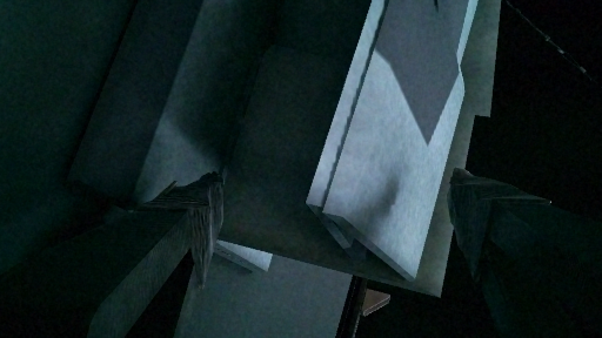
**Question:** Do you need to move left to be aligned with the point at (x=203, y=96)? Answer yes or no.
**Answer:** yes

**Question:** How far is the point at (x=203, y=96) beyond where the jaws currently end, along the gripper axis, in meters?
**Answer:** 0.033 meters

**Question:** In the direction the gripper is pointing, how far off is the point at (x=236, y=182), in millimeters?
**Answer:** 35 millimeters

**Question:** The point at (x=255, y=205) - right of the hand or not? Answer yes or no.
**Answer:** no

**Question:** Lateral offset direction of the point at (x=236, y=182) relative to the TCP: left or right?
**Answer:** left

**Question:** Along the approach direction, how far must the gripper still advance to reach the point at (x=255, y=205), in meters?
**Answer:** 0.029 meters

